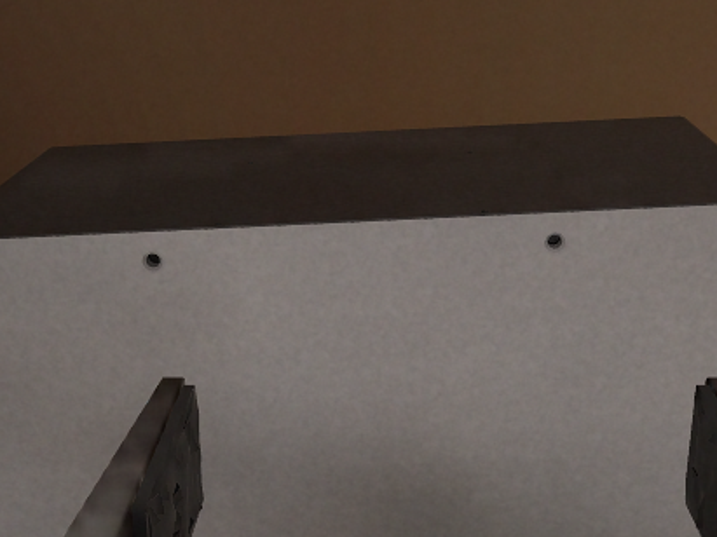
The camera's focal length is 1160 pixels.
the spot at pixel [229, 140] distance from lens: 0.961 m
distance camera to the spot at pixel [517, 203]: 0.725 m
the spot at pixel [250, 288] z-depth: 0.728 m
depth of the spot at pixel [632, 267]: 0.715 m
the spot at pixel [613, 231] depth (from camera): 0.708 m
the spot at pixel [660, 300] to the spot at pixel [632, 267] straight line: 0.029 m
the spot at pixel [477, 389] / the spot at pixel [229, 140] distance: 0.338 m
